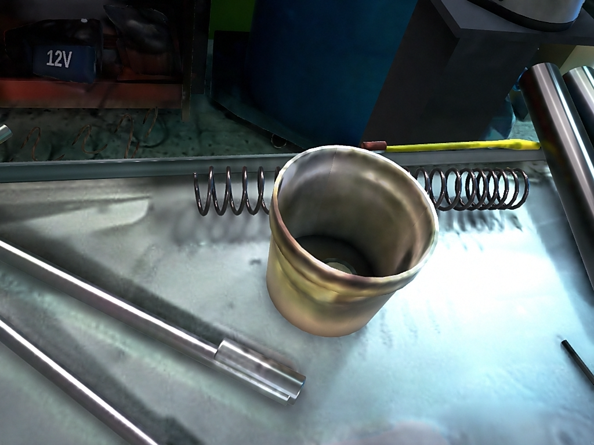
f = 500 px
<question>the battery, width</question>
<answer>13.7cm.</answer>
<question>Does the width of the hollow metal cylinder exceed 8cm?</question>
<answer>Yes.</answer>
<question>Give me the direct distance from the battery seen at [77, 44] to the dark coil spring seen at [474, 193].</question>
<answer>113.6cm.</answer>
